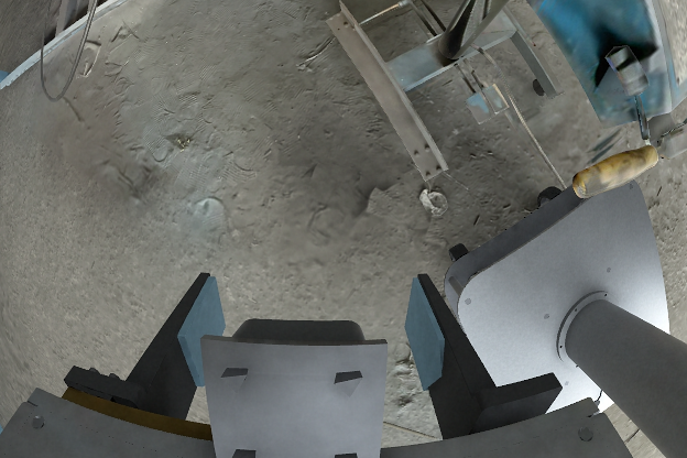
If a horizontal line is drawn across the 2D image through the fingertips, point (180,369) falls below it.
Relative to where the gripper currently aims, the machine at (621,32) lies 0.27 metres to the right and 0.17 metres up.
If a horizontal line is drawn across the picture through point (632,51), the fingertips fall below it.
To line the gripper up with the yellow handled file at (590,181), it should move 0.23 metres to the right and 0.03 metres up.
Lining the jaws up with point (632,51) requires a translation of 0.28 metres to the right and 0.15 metres up.
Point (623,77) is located 0.30 metres from the end effector's fingertips.
